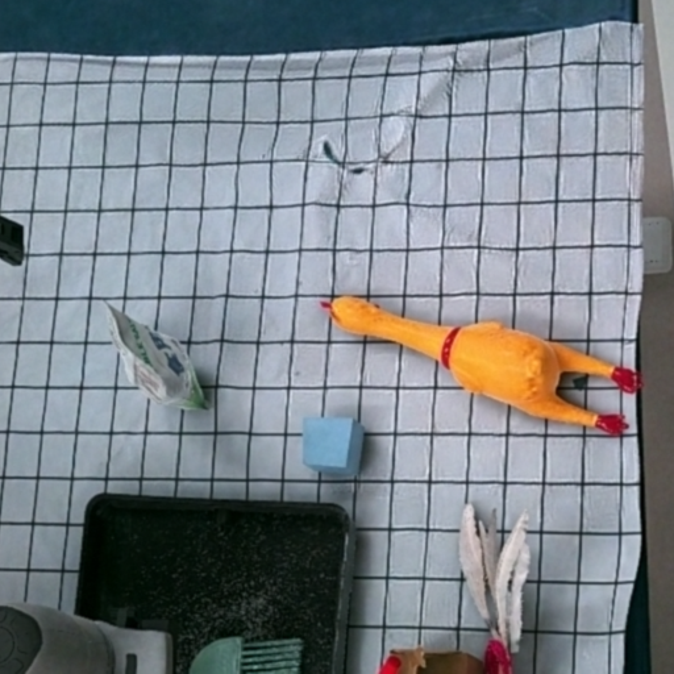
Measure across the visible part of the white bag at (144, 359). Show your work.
Physical span ≈ 6.3 cm
Edges: (125, 370), (178, 342)
Span in pixels = √((178 − 125)² + (370 − 342)²) = 60 px
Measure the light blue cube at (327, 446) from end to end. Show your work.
Physical span ≈ 6.2 cm
Edges: (302, 446), (362, 446)
Span in pixels = 362 − 302 = 60 px
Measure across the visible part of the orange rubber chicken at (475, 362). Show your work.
Physical span ≈ 7.1 cm
Edges: (466, 389), (490, 321)
Span in pixels = √((490 − 466)² + (389 − 321)²) = 72 px
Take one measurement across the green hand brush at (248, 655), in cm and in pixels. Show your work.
Physical span ≈ 10.5 cm
Edges: (197, 655), (299, 655)
Span in pixels = 299 − 197 = 102 px
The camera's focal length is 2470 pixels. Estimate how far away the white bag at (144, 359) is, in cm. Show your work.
Depth = focal length × physical span / span in pixels = 2470 × 6.3 / 60 = 259.4 cm
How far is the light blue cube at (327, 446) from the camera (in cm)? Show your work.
Depth = focal length × physical span / span in pixels = 2470 × 6.2 / 60 = 255.2 cm
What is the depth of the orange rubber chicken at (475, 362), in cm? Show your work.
Depth = focal length × physical span / span in pixels = 2470 × 7.1 / 72 = 243.6 cm
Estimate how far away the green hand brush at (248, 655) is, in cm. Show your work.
Depth = focal length × physical span / span in pixels = 2470 × 10.5 / 102 = 254.3 cm
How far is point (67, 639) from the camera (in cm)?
210.0
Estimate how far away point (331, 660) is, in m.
2.368
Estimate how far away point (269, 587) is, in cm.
243.9
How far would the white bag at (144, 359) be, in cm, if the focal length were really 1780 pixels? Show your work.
Depth = focal length × physical span / span in pixels = 1780 × 6.3 / 60 = 186.9 cm
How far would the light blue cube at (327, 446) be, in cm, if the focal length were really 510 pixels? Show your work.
Depth = focal length × physical span / span in pixels = 510 × 6.2 / 60 = 52.7 cm
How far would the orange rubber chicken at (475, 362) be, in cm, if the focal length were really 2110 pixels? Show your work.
Depth = focal length × physical span / span in pixels = 2110 × 7.1 / 72 = 208.1 cm
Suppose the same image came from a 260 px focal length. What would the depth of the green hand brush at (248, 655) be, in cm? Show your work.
Depth = focal length × physical span / span in pixels = 260 × 10.5 / 102 = 26.8 cm
